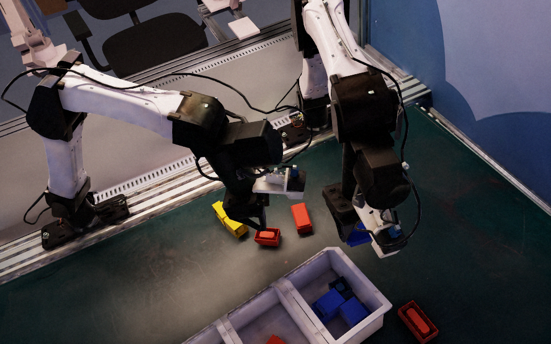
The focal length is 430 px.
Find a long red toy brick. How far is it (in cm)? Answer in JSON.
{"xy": [423, 325], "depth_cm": 72.6}
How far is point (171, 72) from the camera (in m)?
1.403
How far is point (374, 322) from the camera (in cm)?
72.2
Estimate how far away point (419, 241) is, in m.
0.857
